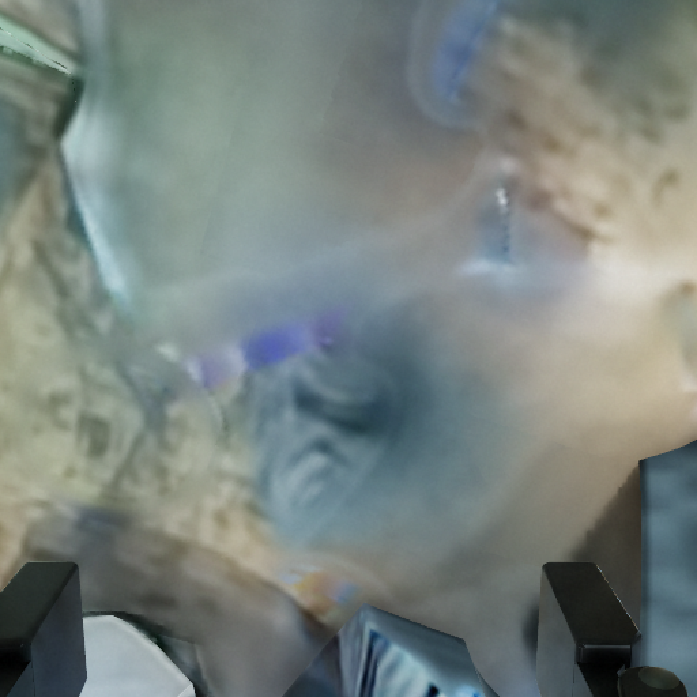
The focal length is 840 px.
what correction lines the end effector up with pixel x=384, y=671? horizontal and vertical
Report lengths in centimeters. 1.6 to the right, then 8.9 down
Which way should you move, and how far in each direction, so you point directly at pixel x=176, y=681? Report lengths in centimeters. 4.8 to the left, then 9.5 down
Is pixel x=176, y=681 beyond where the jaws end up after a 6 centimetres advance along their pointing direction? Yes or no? yes
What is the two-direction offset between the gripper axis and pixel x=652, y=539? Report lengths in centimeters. 9.4 to the right, then 4.7 down
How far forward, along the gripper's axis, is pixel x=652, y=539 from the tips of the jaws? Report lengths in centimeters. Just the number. 12.3
